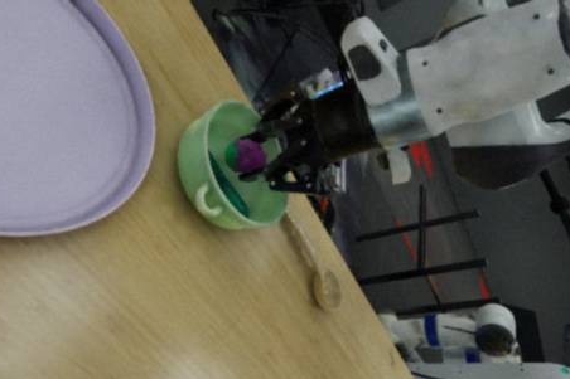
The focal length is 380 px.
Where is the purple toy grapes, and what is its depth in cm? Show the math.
Pixel: (240, 159)
Edges: (224, 155), (267, 155)
Span in the image = 267 - 224 = 43 px
Physical span ~ 5.2 cm
Depth = focal length * physical span / span in the image = 380 * 5.2 / 43 = 46.0 cm
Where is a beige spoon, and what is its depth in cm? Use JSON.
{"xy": [327, 288], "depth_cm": 64.0}
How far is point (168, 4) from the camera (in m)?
0.477
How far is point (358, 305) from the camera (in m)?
0.746
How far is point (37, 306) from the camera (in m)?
0.271
